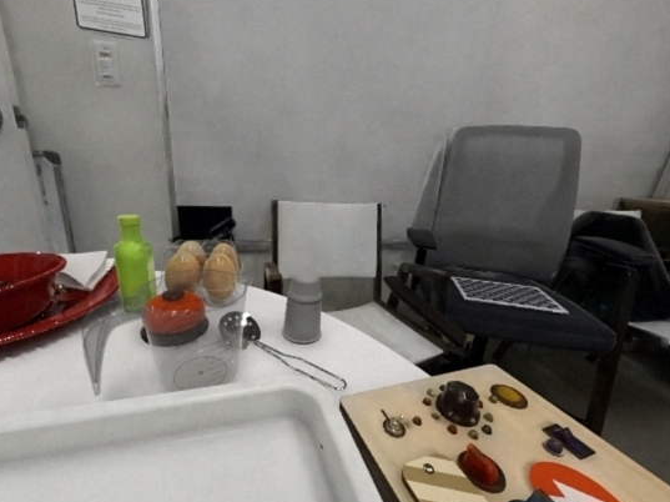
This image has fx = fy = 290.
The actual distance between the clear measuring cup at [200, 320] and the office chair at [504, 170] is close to one hundred forty centimetres.
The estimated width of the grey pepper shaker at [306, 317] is four centimetres.
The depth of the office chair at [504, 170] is one hundred eighteen centimetres.
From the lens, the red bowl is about thirty-seven centimetres away.
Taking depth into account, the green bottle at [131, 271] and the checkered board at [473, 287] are one hundred thirteen centimetres apart.
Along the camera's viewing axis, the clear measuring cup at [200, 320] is twenty centimetres out.
